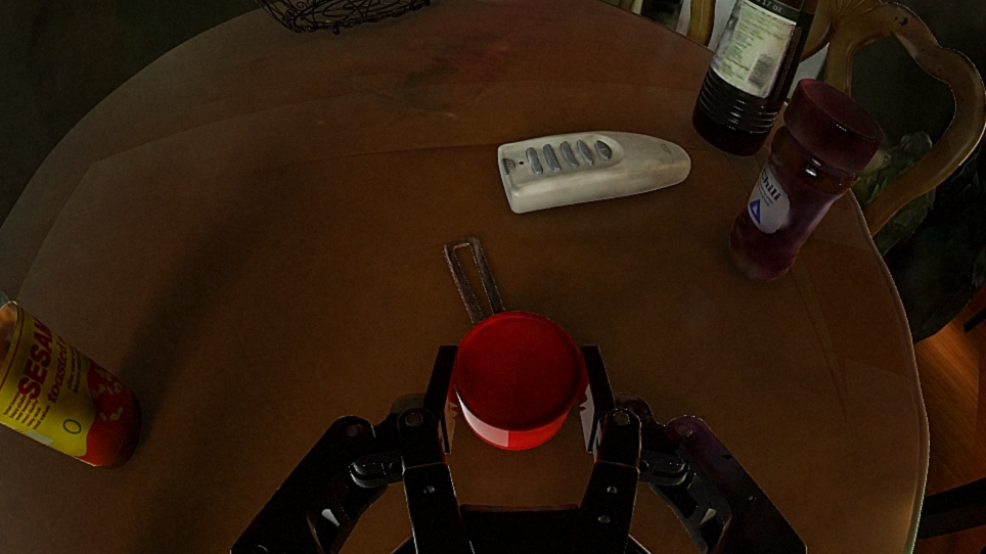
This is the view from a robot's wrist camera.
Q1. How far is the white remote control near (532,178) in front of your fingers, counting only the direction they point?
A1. 10.5 centimetres

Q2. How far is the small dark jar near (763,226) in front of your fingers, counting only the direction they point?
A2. 5.4 centimetres

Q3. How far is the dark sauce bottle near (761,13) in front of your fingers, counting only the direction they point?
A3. 12.3 centimetres

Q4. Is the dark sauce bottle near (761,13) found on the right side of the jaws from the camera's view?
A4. yes

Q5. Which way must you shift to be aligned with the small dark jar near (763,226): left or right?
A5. right

